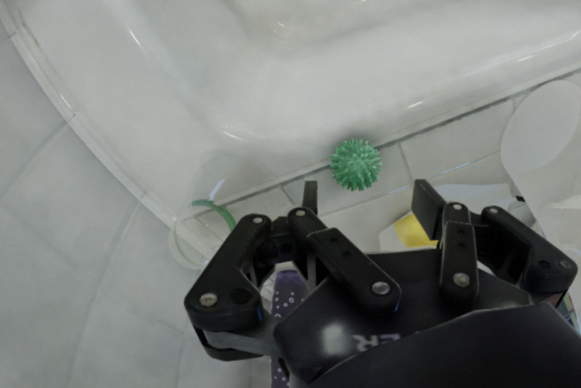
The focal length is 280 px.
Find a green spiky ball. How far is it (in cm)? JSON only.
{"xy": [347, 163], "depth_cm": 20.2}
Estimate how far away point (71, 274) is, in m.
0.14
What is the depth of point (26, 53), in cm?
13.6
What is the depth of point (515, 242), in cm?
9.7
